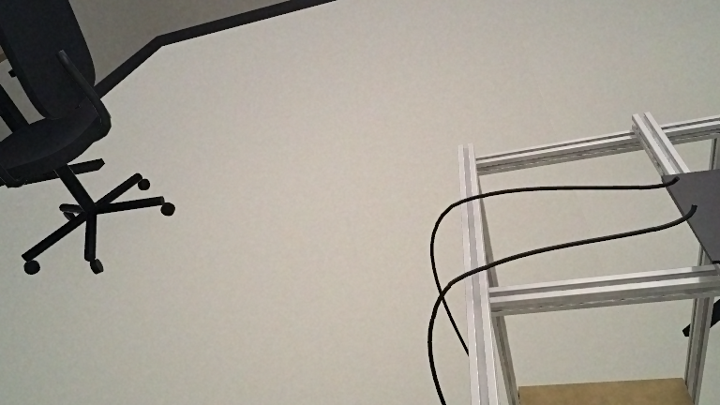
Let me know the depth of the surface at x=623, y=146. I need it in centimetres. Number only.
64.1

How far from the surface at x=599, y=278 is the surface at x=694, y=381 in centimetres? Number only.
58.9

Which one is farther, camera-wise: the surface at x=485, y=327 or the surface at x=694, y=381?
surface at x=694, y=381

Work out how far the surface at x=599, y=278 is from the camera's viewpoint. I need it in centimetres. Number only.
47.3

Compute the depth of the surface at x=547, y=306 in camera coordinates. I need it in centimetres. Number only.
48.1

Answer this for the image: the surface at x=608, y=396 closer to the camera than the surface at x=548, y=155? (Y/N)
N

